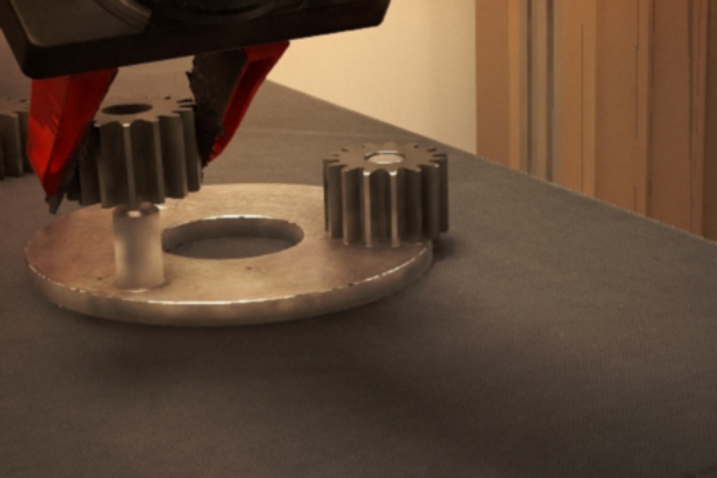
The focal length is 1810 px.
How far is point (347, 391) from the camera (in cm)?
50.1
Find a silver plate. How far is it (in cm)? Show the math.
Pixel: (122, 272)
Opposite edges: (25, 265), (432, 244)
Size in the image = sqrt((432 - 25)**2 + (265 - 244)**2) = 408 px
Physical size ~ 13.4 cm
Depth = focal length * physical size / size in the image = 1810 * 13.4 / 408 = 59.4 cm
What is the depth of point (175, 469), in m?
0.452
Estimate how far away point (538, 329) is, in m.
0.545
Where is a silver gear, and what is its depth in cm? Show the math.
Pixel: (384, 190)
Opposite edges: (324, 196), (448, 192)
Size in the image = sqrt((448 - 324)**2 + (196 - 192)**2) = 124 px
Physical size ~ 4.2 cm
Depth = focal length * physical size / size in the image = 1810 * 4.2 / 124 = 61.3 cm
